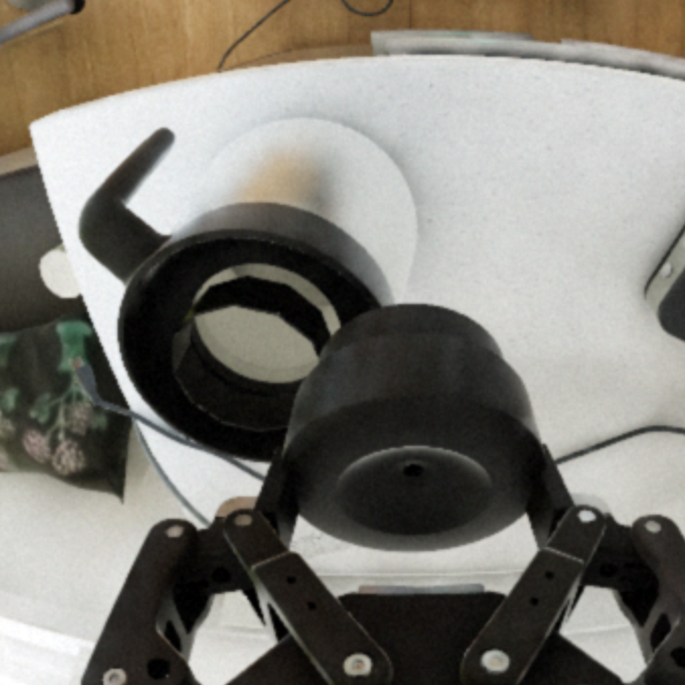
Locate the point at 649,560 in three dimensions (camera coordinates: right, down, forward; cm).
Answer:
(7.7, 5.4, 10.2)

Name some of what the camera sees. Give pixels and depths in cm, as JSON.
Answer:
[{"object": "silver carafe", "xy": [236, 292], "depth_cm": 20.7}]

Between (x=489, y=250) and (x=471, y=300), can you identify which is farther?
(x=471, y=300)

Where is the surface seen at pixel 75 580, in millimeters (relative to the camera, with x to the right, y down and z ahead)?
(-456, 383, 701)

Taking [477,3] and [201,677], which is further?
[477,3]

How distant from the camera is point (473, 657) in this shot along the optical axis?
7.9cm

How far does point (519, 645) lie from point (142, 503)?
0.876 m

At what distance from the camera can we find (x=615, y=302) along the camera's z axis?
37.9 cm

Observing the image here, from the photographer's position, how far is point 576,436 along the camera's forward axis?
1.554 feet

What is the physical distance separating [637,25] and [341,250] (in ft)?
4.067

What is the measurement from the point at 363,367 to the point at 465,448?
37 mm

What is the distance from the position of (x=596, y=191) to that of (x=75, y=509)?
0.944 meters

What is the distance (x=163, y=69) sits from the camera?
1.111 metres

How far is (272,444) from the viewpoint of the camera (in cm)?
26.8

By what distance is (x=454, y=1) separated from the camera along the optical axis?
961mm

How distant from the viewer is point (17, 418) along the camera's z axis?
79.9 centimetres

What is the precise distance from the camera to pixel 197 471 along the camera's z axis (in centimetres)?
55.6

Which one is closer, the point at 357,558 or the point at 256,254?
the point at 256,254
